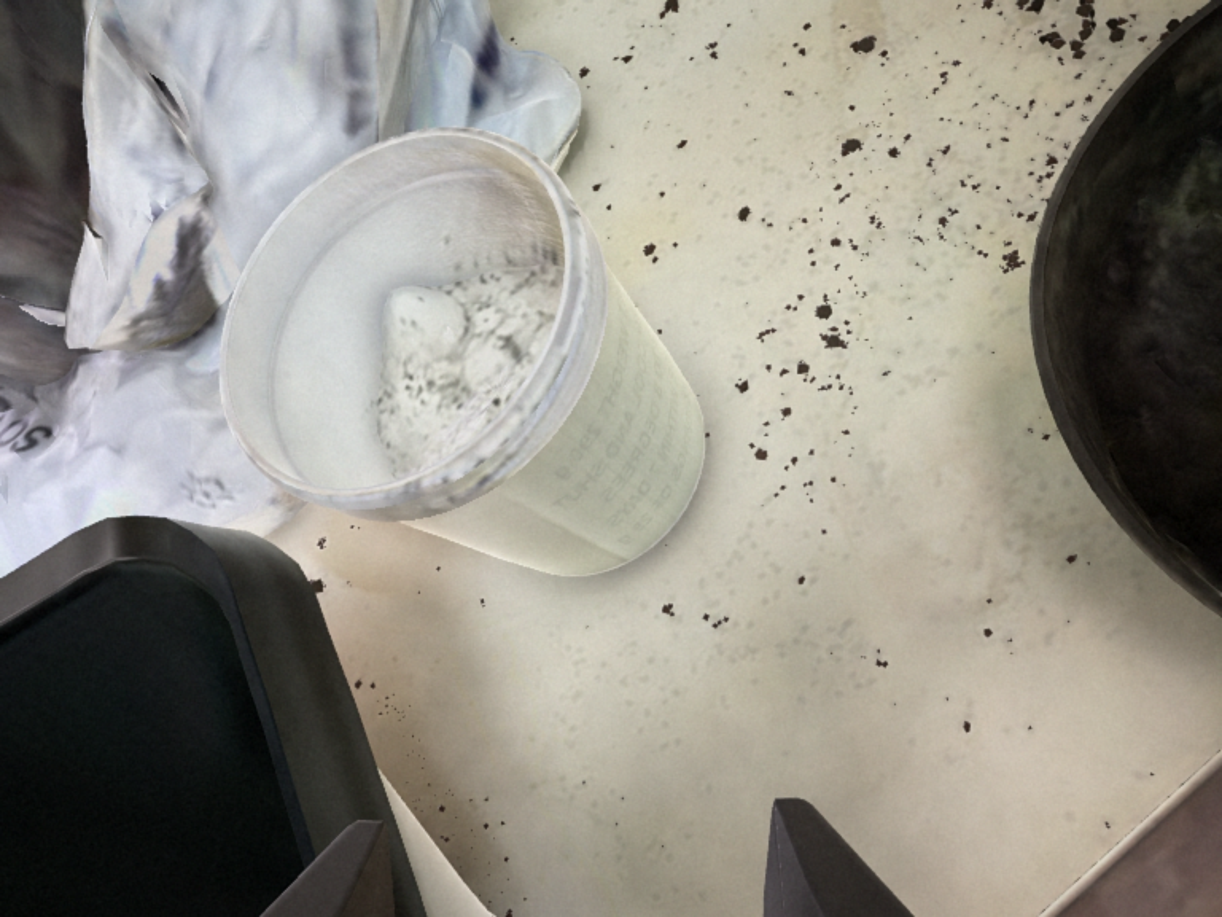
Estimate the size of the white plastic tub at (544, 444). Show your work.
True size: about 12.2 cm
Edge pixels: (242, 272), (698, 404)
Size in pixels = sqrt((698 - 242)^2 + (404 - 272)^2) = 475 px
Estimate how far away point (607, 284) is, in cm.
26.7
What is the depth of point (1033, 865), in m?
0.27
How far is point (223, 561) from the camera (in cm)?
19.6
